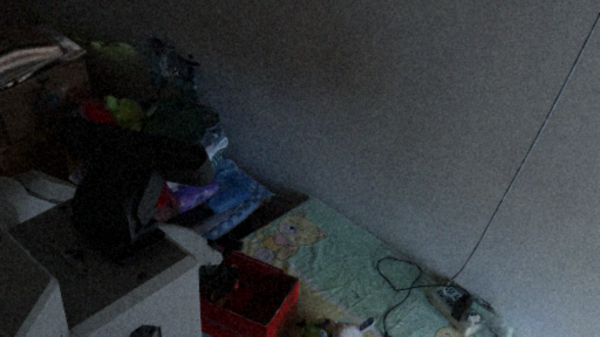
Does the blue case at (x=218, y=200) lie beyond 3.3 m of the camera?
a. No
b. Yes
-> a
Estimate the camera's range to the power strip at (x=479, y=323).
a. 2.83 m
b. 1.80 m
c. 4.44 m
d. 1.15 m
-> b
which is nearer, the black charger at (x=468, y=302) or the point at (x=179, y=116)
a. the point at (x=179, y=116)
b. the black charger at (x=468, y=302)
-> b
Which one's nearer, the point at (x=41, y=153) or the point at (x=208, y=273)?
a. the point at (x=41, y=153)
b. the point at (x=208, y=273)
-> b
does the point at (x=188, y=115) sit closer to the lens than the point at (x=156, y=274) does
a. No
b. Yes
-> a
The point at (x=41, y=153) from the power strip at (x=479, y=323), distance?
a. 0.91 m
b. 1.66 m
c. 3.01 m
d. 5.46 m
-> b
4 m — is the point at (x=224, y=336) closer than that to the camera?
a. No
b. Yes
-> b
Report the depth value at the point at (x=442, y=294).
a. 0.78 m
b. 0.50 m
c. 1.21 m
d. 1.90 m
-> d
